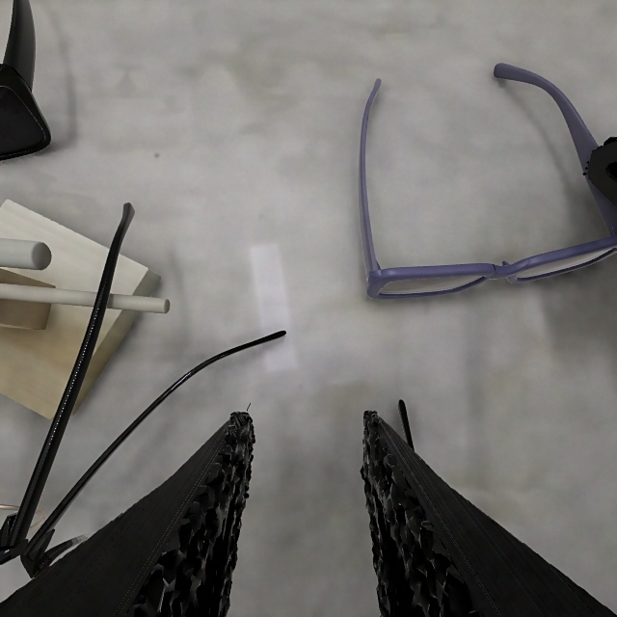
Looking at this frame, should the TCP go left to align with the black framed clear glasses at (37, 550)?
Yep
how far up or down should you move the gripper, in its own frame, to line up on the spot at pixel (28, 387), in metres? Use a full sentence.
The gripper's vertical error to the spot at pixel (28, 387), expressed in its own frame, is 0.036 metres down.
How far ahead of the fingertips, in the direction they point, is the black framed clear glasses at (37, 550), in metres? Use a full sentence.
In the pointing direction, the distance still to close between the jaws and the black framed clear glasses at (37, 550) is 0.007 metres.
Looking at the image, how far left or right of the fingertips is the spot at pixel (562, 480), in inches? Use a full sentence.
To be in line with the spot at pixel (562, 480), the fingertips should slide 5.5 inches to the right.
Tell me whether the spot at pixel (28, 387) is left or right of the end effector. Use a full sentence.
With the gripper as reference, the spot at pixel (28, 387) sits to the left.
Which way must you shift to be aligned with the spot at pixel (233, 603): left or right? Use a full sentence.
To grasp the spot at pixel (233, 603), the jaws have to slide left.
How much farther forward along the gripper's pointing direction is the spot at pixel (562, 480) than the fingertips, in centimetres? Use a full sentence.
In the gripper's forward direction, the gap from the tips to the spot at pixel (562, 480) measures 5.4 centimetres.
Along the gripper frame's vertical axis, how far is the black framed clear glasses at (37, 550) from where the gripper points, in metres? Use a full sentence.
For the arm to point straight at the black framed clear glasses at (37, 550), its up/down shift in the end effector's frame is 0.073 metres down.
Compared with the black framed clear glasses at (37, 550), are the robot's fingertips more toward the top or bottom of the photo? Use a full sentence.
The robot's fingertips are closer to the top edge than the black framed clear glasses at (37, 550).
